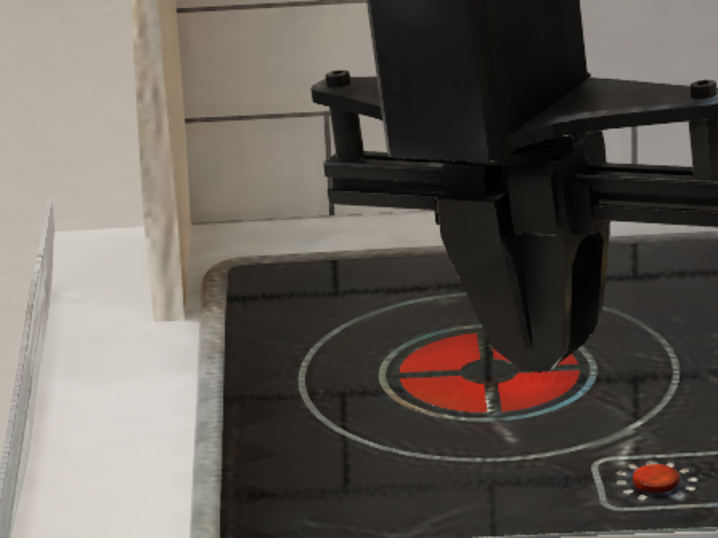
- closer to camera (the surface at [705, 220] vs the surface at [440, 458]): The surface at [705, 220].
- dist the surface at [413, 20] to the surface at [142, 431]: 0.233 m.
- the surface at [211, 464] camera range: 0.759 m.
- the surface at [73, 310] distance from viewpoint: 0.863 m.
- the surface at [667, 97] or the surface at [142, 431] in front: The surface at [667, 97].
- measured depth of the surface at [413, 20]: 0.588 m.
- 3D distance between the surface at [73, 310] and the surface at [211, 464]: 0.121 m.
- point-to-point distance the surface at [440, 458]–the surface at [705, 220]: 0.170 m.
